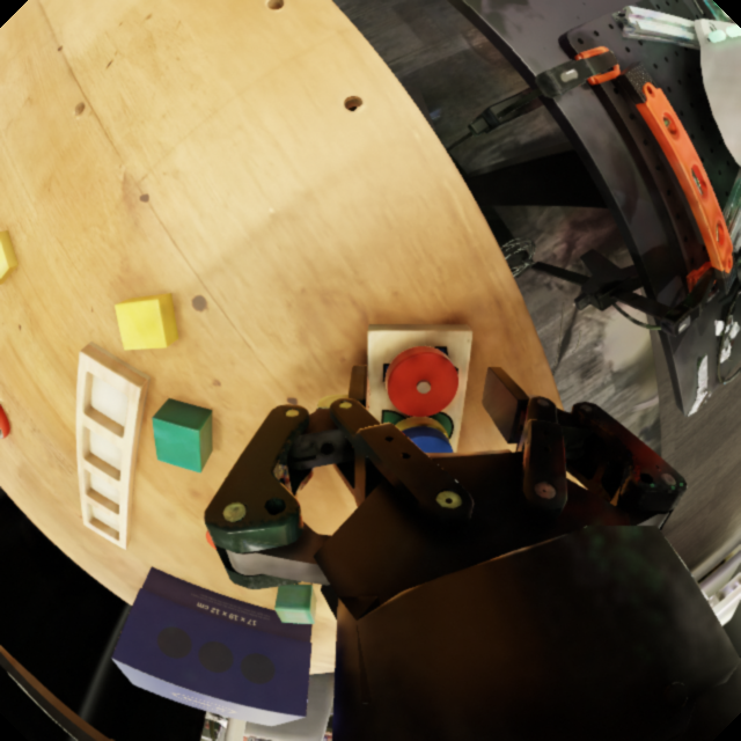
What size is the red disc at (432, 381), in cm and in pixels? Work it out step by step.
Actual size ≈ 3.6 cm
Edge pixels: (385, 381), (458, 381)
Apparent size = 458 - 385 = 73 px
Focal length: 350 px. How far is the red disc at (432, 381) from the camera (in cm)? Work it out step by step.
Distance = focal length * actual size / apparent size = 350 * 3.6 / 73 = 17.3 cm
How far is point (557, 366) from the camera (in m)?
1.157
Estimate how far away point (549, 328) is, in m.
1.094
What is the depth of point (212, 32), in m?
0.107
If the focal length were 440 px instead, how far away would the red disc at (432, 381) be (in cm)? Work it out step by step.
Distance = focal length * actual size / apparent size = 440 * 3.6 / 73 = 21.7 cm
